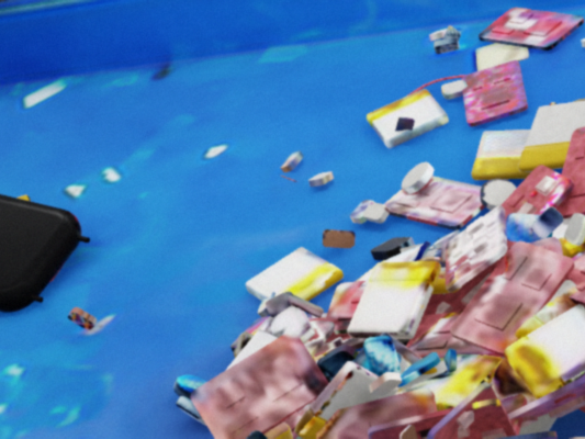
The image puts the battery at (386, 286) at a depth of 20.1 in.
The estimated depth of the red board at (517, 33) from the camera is 24.7 in.
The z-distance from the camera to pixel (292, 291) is 21.6 in.
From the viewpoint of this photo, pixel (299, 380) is 19.6 in away.
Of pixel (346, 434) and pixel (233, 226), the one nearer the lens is pixel (346, 434).
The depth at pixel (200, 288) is 22.6 in.
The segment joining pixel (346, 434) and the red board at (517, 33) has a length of 7.4 in.
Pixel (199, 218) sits 23.8 in from the camera.
